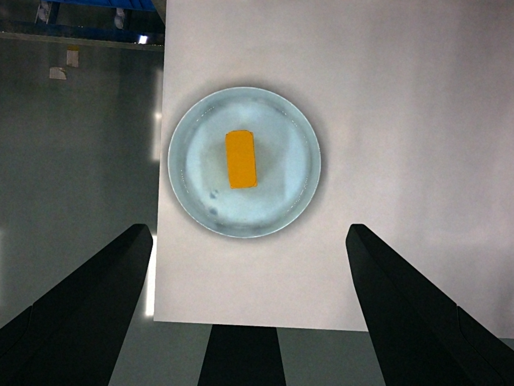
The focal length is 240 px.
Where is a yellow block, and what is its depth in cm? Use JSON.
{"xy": [238, 174], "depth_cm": 25.6}
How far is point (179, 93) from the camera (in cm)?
30.6
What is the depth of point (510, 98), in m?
0.32
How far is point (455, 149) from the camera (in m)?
0.32
